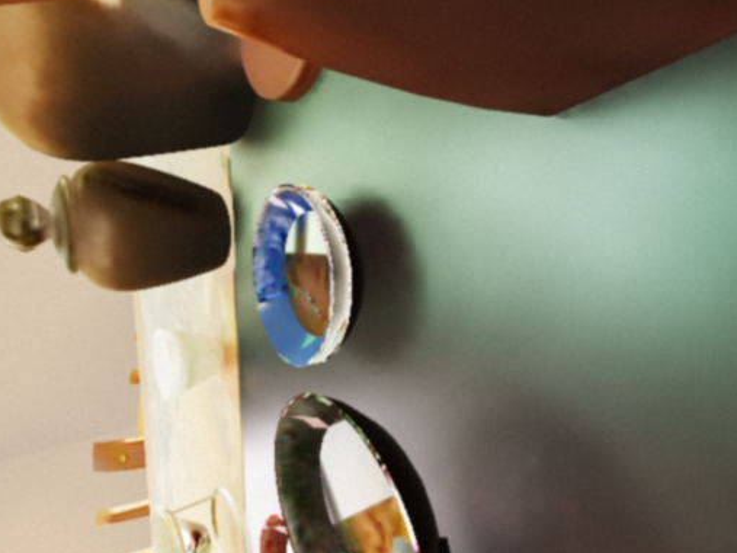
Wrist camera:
Question: So how far away from us is the small white cup at (169, 368) in this picture (m)? Just the number.
Answer: 0.409

Question: Find the distance between the spot at (188, 98) and the camera. Report lengths in m. Just the number.
Answer: 0.282

Question: Less than 0.59 m from the camera: is that where the small dark brown jar at (146, 237) is?
Answer: Yes.

Question: Depth to the spot at (210, 76), please. Report lengths in m. Just the number.
Answer: 0.285

Question: Which one is closer to the lens, the spot at (675, 5) or the bright blue tea cup at (285, 269), in this image?
Answer: spot at (675, 5)

